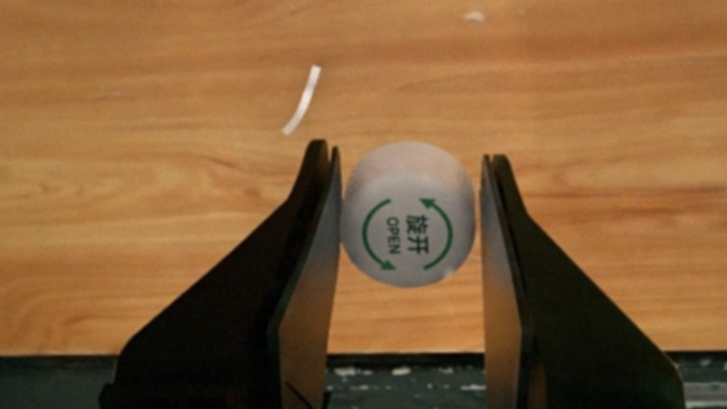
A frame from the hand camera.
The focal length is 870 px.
What does the white bottle cap at pixel [404, 200] measure across?
Answer:
About 2.9cm, judging by the image.
Can you tell how far the white bottle cap at pixel [404, 200] is from the camera?
Answer:
18.6cm.
How far are the thin white scrap at pixel [303, 103] and the white bottle cap at pixel [404, 200] from each other?
Answer:
That's roughly 14.1cm.
